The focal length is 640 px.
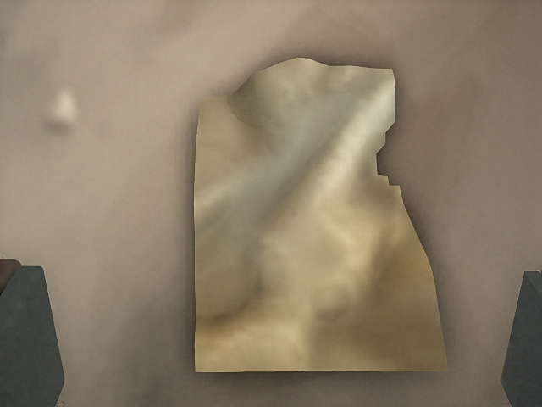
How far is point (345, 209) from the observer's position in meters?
0.129

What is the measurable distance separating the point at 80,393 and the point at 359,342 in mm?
64

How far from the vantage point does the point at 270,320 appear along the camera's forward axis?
0.119m

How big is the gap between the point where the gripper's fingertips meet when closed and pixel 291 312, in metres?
0.026

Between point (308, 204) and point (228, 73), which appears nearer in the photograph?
point (308, 204)

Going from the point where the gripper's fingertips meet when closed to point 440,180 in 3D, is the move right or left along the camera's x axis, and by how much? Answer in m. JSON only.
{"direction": "right", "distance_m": 0.037}

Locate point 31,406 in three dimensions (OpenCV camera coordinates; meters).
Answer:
(-0.032, 0.027, 0.084)

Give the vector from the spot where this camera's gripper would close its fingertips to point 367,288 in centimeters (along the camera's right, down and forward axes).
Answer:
(1.7, -0.2, 2.7)

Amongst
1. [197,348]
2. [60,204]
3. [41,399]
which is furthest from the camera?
[60,204]

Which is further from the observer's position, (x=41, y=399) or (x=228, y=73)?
(x=228, y=73)

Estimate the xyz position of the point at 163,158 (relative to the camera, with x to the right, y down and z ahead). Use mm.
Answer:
(-25, -10, 147)

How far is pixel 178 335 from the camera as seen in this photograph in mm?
141

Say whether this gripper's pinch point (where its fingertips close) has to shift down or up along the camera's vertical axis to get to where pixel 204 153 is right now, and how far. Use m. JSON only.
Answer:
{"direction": "up", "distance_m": 0.028}

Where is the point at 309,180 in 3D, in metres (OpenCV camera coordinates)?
(0.008, -0.005, 0.129)

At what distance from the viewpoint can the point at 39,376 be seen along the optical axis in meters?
0.087

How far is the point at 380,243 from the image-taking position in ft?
0.416

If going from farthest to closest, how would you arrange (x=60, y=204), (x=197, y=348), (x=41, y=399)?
(x=60, y=204) → (x=197, y=348) → (x=41, y=399)

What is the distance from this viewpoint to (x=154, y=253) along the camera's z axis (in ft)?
0.471

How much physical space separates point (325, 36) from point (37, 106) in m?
0.069

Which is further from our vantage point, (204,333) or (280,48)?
(280,48)

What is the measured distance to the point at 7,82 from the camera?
149 mm

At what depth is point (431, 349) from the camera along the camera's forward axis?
112 millimetres

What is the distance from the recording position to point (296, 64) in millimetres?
138

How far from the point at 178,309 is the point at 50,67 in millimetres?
64

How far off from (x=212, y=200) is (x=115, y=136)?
0.034 meters

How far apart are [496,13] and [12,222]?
12.3 centimetres

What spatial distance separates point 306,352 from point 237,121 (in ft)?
0.173
